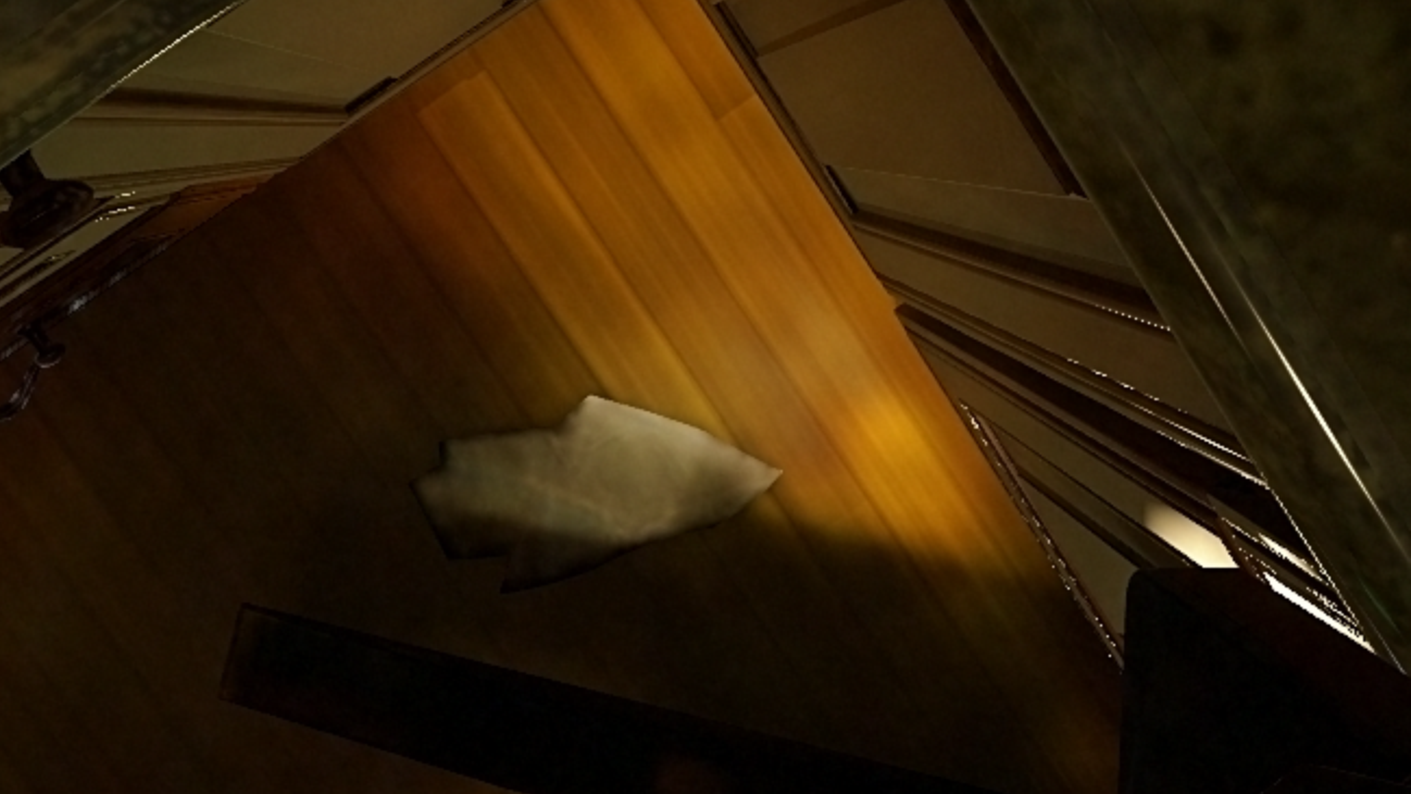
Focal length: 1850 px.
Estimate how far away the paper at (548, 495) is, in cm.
132.6
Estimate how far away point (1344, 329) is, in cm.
39.3
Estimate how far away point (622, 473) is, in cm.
132.5
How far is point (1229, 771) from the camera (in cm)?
9.9
